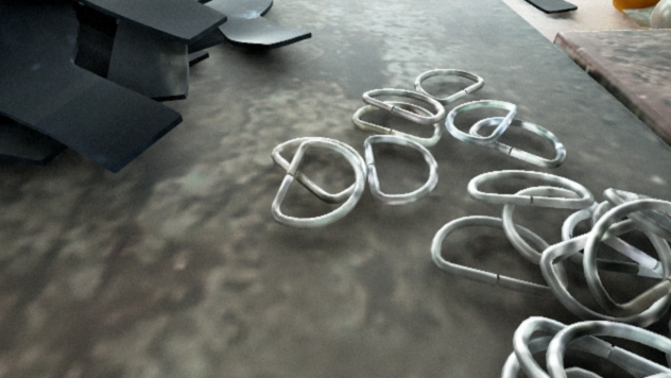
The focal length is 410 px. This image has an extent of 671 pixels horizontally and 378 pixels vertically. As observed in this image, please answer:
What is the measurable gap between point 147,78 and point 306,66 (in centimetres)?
5.1

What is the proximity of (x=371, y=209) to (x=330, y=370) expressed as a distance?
1.39 inches

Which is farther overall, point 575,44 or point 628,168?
point 575,44

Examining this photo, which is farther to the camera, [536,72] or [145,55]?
[536,72]

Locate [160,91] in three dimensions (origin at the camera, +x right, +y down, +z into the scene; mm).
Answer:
(-44, -25, 107)

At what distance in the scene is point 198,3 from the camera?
0.125 m

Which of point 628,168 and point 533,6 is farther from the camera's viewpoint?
point 533,6

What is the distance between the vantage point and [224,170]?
98 millimetres

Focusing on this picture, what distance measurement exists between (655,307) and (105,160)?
4.12 inches

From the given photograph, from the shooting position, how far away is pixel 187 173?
97mm

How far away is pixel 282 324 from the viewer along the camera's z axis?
0.069 meters

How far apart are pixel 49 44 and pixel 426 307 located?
0.116 m

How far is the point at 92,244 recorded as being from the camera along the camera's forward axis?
0.268ft

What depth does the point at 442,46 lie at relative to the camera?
0.156 meters

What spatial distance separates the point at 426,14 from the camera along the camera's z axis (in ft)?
0.601

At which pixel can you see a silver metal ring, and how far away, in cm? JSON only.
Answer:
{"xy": [407, 115], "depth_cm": 10.8}

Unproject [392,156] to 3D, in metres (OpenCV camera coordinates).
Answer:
(0.014, -0.008, 0.103)

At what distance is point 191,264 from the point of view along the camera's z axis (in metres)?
0.078
